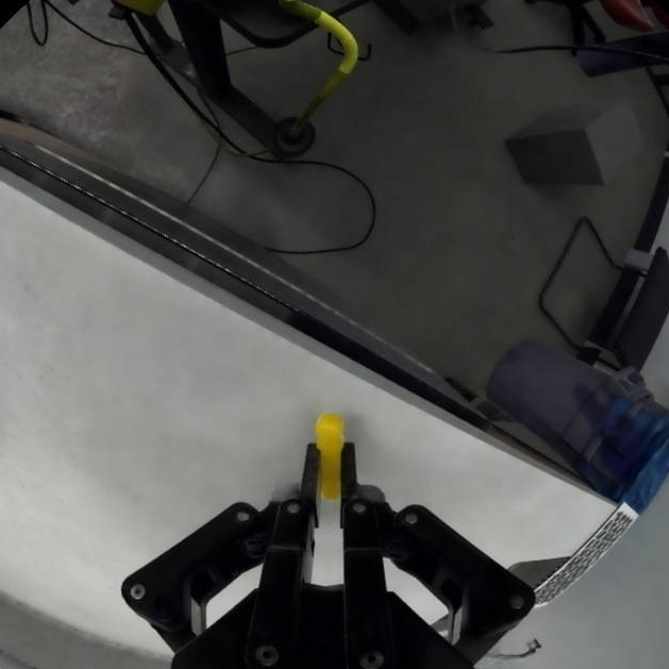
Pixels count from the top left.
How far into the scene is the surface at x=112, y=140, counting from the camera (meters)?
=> 0.720 m.
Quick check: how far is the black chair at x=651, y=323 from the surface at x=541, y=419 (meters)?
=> 0.711 m.
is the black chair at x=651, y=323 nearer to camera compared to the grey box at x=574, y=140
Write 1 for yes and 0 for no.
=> 0
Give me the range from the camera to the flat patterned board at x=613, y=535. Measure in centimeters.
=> 50.3 cm.
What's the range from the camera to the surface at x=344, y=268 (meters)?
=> 1.034 m.
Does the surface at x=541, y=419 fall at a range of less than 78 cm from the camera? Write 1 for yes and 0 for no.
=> 0
